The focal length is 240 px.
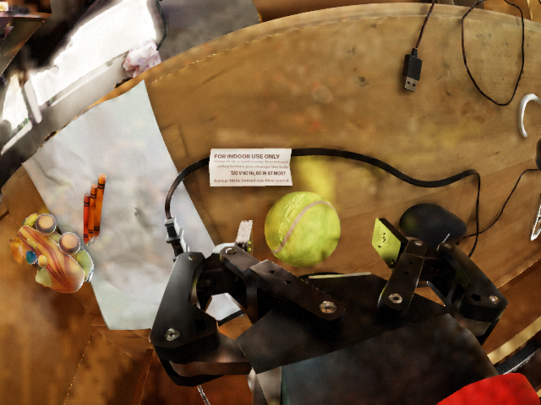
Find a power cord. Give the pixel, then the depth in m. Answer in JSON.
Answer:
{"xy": [220, 166], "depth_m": 0.176}

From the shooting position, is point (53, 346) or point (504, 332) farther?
point (504, 332)

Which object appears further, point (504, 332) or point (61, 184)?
point (504, 332)

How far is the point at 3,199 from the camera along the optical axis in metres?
0.211

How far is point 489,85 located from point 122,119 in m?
0.359

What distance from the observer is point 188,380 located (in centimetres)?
6.5

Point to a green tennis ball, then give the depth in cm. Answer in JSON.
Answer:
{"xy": [314, 220], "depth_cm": 16.8}

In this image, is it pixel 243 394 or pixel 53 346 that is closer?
pixel 53 346

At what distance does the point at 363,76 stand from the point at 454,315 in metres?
0.175

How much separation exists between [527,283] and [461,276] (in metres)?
0.543

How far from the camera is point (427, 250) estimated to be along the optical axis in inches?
4.56

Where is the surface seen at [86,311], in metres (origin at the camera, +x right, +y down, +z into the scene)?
(-0.344, 0.205, 0.327)

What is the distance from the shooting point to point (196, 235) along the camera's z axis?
0.237 m

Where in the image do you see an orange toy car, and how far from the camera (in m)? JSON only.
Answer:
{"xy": [72, 264], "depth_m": 0.219}

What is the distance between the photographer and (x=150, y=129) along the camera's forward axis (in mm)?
181

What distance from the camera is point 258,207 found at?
22.4 cm

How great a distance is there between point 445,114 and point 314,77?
0.134 m

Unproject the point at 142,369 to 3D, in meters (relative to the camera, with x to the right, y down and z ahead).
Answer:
(-0.219, 0.288, 0.303)

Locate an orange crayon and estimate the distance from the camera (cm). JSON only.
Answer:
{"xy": [101, 180], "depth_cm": 19.5}

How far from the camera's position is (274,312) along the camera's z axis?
0.263 feet

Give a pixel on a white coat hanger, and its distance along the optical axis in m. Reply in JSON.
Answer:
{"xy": [521, 111], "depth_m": 0.159}

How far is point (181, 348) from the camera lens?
0.060 meters
